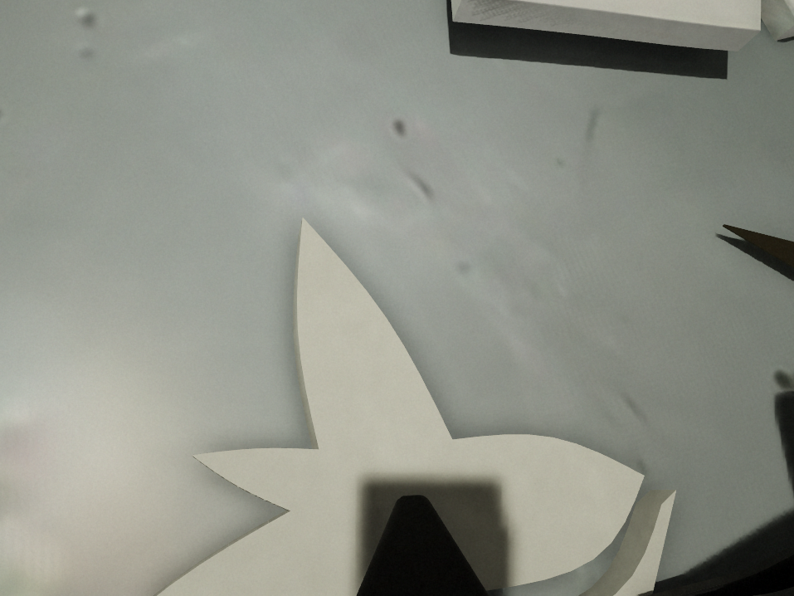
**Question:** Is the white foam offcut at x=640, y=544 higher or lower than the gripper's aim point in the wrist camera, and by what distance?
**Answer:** 2.1 cm down.

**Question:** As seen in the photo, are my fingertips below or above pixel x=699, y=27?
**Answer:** Below.

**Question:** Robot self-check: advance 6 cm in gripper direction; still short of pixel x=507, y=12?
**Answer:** Yes.

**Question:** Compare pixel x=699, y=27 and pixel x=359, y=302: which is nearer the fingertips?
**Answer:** Pixel x=359, y=302.

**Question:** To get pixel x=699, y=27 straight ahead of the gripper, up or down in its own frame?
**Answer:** Up.

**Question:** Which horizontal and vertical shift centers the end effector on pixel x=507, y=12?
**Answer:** 2.6 cm to the right and 8.0 cm up.

